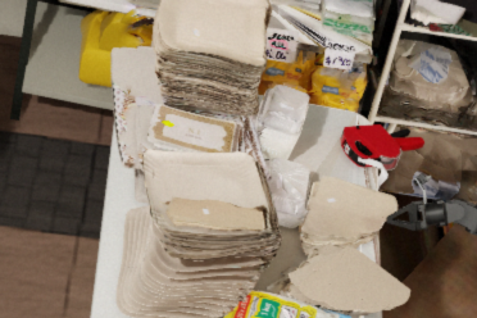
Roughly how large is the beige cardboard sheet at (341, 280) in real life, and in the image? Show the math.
True size: about 20.1 cm
Opposite edges: (318, 262), (380, 310)
Size in the image = sqrt((380 - 318)^2 + (310 - 262)^2) = 78 px
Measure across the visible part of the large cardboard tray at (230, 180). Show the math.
True size: about 28.8 cm
Opposite edges: (146, 191), (265, 195)
Size in the image = sqrt((265 - 146)^2 + (195 - 191)^2) = 119 px
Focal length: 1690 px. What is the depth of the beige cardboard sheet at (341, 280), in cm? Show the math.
Distance = focal length * true size / size in the image = 1690 * 20.1 / 78 = 435.5 cm
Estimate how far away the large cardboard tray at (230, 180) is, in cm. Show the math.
Distance = focal length * true size / size in the image = 1690 * 28.8 / 119 = 409.0 cm
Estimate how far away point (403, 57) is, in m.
5.301
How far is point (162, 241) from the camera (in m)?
3.876
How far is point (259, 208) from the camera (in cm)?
404.3
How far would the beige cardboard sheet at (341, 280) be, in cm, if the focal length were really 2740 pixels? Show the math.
Distance = focal length * true size / size in the image = 2740 * 20.1 / 78 = 706.1 cm
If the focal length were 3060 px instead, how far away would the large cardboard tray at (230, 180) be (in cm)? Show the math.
Distance = focal length * true size / size in the image = 3060 * 28.8 / 119 = 740.6 cm
